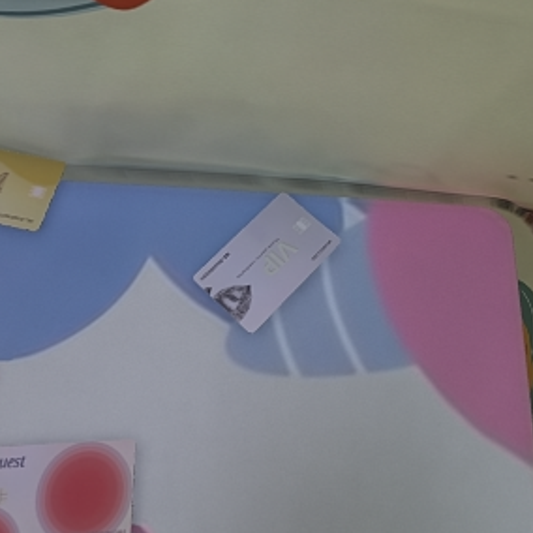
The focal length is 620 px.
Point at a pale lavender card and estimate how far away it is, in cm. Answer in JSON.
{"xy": [241, 274], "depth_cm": 39.9}
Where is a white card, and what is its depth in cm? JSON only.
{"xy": [55, 498], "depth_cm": 34.3}
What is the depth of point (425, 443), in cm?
35.7
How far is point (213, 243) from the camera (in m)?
0.41
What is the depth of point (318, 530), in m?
0.34
